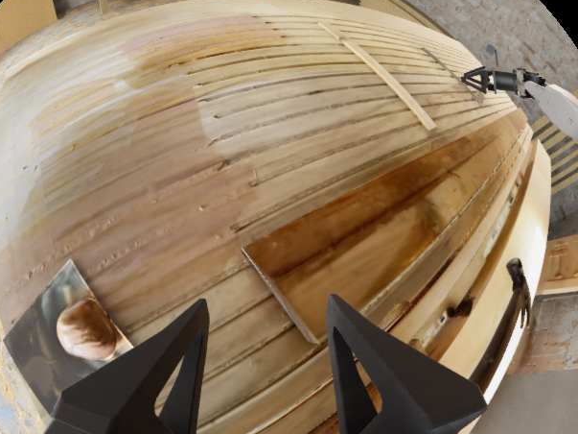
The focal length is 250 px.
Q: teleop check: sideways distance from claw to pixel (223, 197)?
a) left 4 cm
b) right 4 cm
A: a) left 4 cm
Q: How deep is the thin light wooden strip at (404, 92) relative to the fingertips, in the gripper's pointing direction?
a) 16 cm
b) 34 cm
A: b) 34 cm
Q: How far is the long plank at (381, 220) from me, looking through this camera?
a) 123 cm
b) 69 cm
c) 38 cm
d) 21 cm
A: d) 21 cm
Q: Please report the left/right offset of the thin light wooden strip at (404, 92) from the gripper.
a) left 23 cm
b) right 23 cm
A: b) right 23 cm
